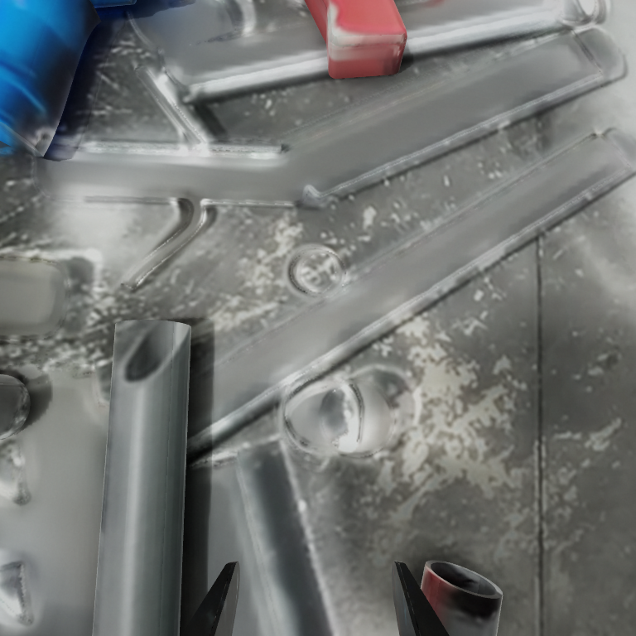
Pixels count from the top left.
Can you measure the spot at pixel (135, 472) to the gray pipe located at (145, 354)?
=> 33 millimeters
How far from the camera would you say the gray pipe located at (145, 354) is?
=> 119 millimeters
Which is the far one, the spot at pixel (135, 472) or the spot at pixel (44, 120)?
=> The spot at pixel (44, 120)
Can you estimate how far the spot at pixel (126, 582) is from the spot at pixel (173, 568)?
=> 12 millimeters
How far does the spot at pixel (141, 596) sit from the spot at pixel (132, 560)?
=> 10 millimeters
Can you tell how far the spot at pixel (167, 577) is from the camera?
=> 113 millimeters
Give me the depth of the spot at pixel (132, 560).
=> 109 millimeters
